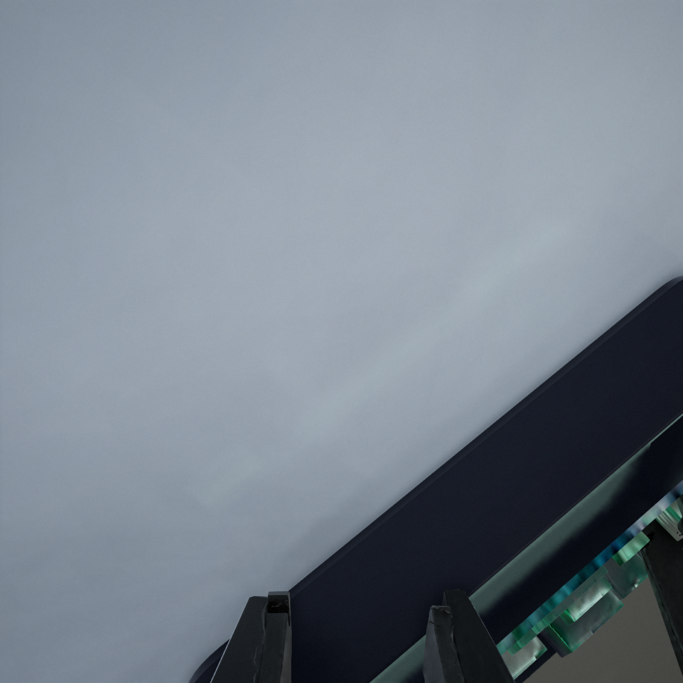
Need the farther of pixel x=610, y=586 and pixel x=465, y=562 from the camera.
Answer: pixel x=610, y=586
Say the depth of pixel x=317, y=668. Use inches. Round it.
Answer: 4
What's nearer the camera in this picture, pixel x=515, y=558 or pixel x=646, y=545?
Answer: pixel x=515, y=558
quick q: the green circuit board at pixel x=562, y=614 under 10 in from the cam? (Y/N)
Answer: Y.
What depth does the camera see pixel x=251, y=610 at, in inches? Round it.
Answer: 4
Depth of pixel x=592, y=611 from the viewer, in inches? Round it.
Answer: 8
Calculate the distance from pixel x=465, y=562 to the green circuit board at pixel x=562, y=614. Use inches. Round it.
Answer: 3
